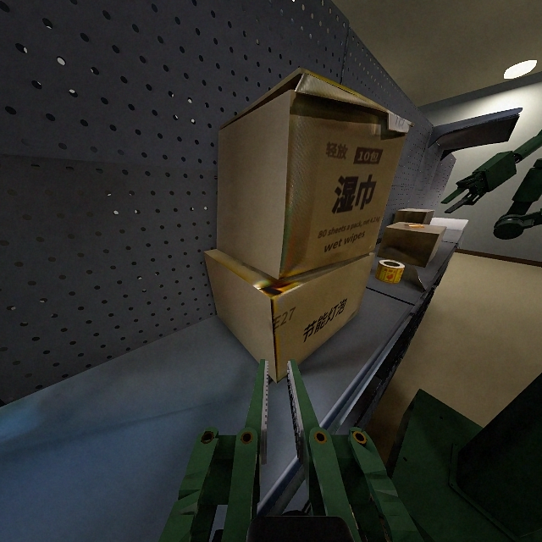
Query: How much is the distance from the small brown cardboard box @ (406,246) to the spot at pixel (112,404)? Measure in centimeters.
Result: 88.9
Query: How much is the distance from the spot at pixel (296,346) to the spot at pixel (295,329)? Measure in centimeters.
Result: 3.2
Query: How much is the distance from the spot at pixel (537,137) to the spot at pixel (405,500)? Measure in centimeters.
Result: 134.3
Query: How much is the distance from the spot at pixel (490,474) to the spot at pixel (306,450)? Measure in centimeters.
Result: 97.8
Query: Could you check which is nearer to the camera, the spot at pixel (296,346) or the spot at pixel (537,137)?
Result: spot at pixel (296,346)
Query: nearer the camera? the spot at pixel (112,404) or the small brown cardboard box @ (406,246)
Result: spot at pixel (112,404)
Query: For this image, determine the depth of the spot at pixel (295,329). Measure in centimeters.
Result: 22.5
